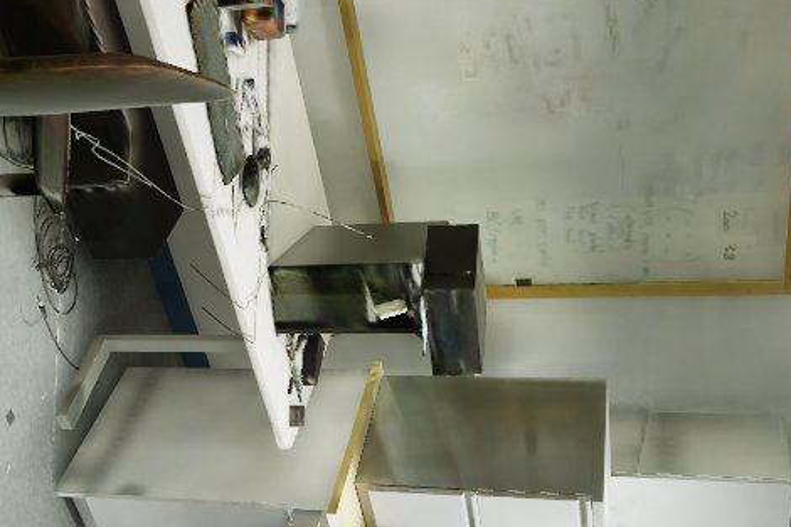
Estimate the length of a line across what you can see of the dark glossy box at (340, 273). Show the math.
Real size ≈ 41.9 cm
Edge pixels: (271, 263), (422, 286)
Apparent size = sqrt((422 - 271)^2 + (286 - 263)^2) = 153 px
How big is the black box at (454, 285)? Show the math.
Real size ≈ 40.6 cm
Edge pixels: (454, 223), (454, 375)
Apparent size = 375 - 223 = 152 px
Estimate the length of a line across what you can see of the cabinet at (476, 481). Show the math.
Real size ≈ 69.8 cm
Edge pixels: (355, 480), (610, 483)
Apparent size = sqrt((610 - 355)^2 + (483 - 480)^2) = 255 px
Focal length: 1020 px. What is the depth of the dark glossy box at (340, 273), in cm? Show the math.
Depth = focal length * real size / apparent size = 1020 * 41.9 / 153 = 279.3 cm
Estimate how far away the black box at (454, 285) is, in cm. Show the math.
Depth = focal length * real size / apparent size = 1020 * 40.6 / 152 = 272.4 cm
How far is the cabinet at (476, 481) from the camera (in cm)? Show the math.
Depth = focal length * real size / apparent size = 1020 * 69.8 / 255 = 279.2 cm
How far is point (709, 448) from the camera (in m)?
3.348
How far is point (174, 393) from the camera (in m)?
3.361
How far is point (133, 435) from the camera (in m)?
3.228
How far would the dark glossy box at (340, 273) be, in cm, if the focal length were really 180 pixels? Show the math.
Depth = focal length * real size / apparent size = 180 * 41.9 / 153 = 49.3 cm
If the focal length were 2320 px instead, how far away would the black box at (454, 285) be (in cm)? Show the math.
Depth = focal length * real size / apparent size = 2320 * 40.6 / 152 = 619.7 cm
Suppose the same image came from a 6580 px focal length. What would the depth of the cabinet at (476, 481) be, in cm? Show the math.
Depth = focal length * real size / apparent size = 6580 * 69.8 / 255 = 1801.1 cm
